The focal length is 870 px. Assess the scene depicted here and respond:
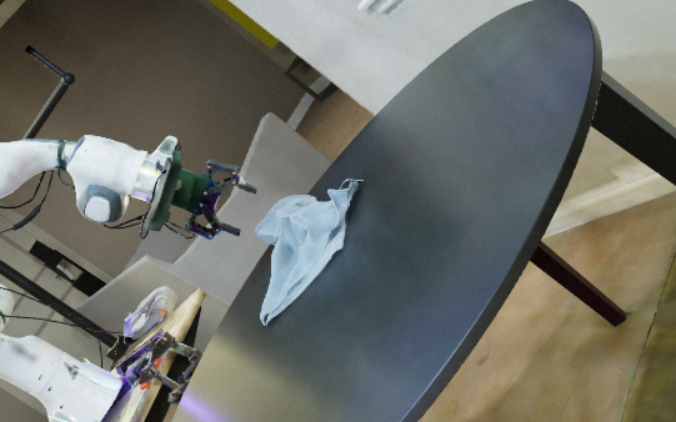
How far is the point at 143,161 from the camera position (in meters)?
1.602

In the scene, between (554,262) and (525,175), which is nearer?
(525,175)

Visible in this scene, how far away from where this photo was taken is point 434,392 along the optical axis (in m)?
0.916

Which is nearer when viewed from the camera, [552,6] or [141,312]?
[552,6]

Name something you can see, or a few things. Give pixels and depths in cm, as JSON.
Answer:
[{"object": "light blue cloth", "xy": [300, 234], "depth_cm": 156.2}]

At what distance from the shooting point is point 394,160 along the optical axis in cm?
153.6

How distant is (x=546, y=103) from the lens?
1.124m

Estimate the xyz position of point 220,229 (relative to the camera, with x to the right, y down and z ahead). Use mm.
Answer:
(-226, 35, 1672)

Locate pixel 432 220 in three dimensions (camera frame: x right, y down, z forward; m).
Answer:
(0.130, 0.013, 1.199)

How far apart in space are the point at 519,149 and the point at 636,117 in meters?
0.212

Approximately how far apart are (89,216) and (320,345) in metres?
0.628

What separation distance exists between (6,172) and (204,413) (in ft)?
1.952

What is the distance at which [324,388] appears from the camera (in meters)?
1.146

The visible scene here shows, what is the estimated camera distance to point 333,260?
1.468 meters

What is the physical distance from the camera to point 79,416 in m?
1.865

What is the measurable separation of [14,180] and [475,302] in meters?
1.071

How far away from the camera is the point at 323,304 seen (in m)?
1.368

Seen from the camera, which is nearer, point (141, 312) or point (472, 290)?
point (472, 290)
